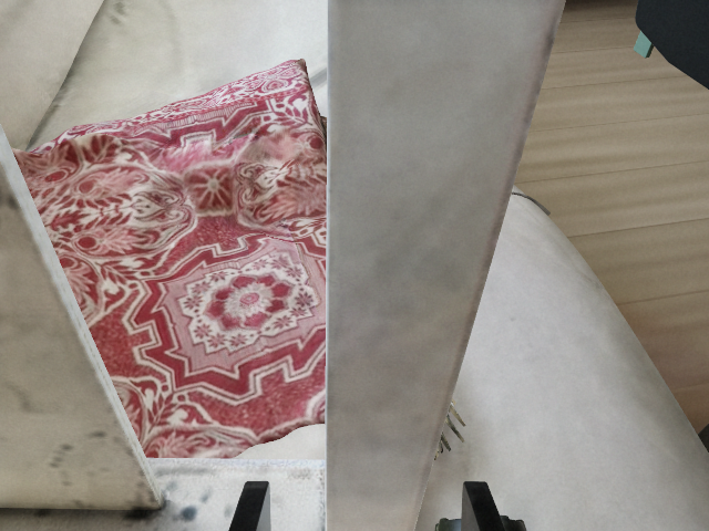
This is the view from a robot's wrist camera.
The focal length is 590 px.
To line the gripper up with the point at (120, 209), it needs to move 211 millimeters to the left.
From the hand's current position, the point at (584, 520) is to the right.
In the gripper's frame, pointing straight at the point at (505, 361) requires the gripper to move down.
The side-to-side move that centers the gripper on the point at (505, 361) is 131 millimeters to the right.
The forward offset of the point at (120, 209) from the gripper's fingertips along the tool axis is 358 millimeters.
